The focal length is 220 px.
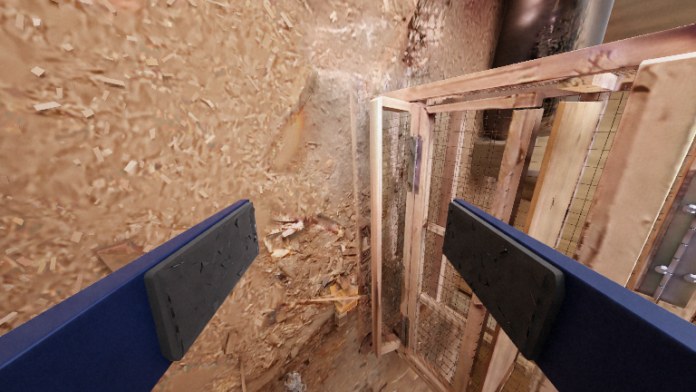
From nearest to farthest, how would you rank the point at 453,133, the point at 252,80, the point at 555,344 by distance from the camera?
the point at 555,344 → the point at 252,80 → the point at 453,133

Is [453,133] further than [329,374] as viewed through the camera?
No

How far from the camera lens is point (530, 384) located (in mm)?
259

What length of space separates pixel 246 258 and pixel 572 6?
0.960m

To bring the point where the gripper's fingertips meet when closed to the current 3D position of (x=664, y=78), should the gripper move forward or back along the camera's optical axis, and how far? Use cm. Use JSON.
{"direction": "forward", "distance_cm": 4.3}

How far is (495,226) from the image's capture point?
68 mm

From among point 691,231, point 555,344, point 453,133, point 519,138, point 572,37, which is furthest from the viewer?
point 572,37

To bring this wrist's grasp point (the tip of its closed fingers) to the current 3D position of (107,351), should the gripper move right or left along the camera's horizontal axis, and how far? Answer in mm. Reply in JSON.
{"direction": "left", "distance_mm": 45}

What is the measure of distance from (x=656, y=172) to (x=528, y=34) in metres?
0.722

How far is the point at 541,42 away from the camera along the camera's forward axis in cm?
62.0

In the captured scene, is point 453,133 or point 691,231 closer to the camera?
point 691,231

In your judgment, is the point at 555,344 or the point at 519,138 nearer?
the point at 555,344

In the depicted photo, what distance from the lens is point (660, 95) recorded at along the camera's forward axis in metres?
0.144

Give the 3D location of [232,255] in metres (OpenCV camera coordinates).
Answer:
(-0.041, 0.021, 0.077)

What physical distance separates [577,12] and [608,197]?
0.766 meters

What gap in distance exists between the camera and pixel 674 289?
19.9cm

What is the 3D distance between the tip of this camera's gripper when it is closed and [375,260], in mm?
400

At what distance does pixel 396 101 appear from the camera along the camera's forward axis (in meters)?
0.374

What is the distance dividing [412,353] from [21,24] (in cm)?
82.2

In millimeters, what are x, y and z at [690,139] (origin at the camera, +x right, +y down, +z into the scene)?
(218, -36, 138)

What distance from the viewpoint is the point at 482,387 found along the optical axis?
0.370m

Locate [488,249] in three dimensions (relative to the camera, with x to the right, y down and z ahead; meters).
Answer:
(0.044, 0.016, 0.067)

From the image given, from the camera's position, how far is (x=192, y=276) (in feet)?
0.186

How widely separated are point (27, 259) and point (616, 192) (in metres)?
0.593

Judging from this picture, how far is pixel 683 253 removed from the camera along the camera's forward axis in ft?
0.622

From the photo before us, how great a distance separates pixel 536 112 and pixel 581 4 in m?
0.672

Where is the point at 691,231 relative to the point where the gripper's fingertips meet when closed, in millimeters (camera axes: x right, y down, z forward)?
(291, 16, 86)
